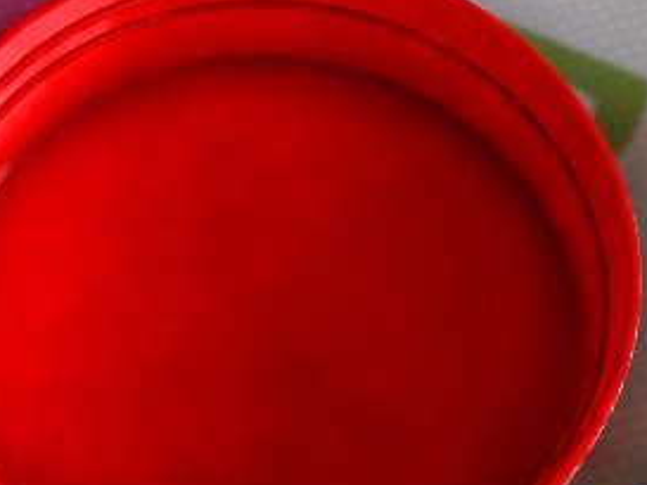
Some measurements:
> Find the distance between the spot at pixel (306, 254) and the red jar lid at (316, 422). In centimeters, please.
1.8 centimeters
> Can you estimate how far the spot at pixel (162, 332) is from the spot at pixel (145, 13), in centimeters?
3.1 centimeters
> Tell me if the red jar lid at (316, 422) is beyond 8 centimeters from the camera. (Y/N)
Y
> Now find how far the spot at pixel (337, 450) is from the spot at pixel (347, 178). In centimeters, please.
2.9 centimeters
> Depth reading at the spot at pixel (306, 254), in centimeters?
15.9 centimeters
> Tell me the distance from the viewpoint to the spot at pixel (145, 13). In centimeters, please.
16.0 centimeters
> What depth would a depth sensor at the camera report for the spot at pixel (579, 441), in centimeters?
13.4 centimeters
